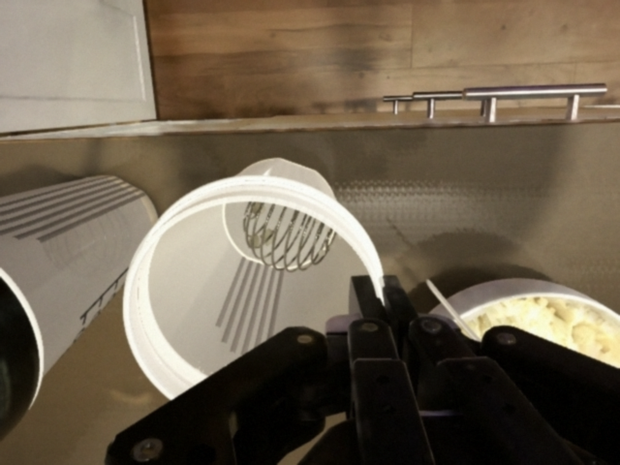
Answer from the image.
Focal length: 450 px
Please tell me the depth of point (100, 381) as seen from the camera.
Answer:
Roughly 36.7cm
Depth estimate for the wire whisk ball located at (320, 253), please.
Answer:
Roughly 25.0cm
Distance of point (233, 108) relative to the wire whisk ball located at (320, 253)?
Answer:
Roughly 103.8cm
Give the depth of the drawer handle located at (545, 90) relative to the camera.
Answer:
Roughly 41.2cm
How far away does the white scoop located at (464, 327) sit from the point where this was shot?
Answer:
Roughly 25.9cm
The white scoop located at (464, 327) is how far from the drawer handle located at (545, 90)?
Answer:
Roughly 27.1cm
